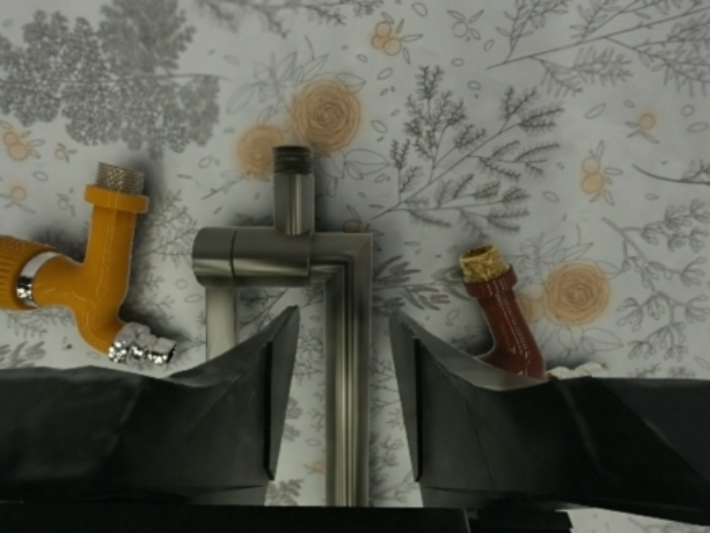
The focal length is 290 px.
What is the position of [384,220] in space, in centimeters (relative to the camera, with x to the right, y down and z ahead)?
(1.6, -2.8, 17.1)

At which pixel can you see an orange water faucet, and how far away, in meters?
[3,265], 0.132 meters

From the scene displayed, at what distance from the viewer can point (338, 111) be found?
0.16 m

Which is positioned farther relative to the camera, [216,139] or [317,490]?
[317,490]

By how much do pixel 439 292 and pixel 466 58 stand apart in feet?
0.43

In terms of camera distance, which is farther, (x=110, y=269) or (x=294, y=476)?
(x=294, y=476)

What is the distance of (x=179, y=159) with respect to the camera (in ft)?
0.53

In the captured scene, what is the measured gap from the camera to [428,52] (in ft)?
0.52

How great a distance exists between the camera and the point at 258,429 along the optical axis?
0.09 meters

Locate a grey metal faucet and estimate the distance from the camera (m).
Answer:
(258,259), 0.139 m

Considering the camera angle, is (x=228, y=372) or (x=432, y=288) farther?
(x=432, y=288)

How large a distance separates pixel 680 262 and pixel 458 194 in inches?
5.51

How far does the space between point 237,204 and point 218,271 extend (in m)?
0.05

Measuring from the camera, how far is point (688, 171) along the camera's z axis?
0.17 metres

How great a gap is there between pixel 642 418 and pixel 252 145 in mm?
180

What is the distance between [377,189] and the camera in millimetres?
168

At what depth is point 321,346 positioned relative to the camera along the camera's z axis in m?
0.18

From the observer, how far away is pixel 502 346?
16.5cm

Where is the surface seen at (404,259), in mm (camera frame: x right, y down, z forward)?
(29, -4, 175)
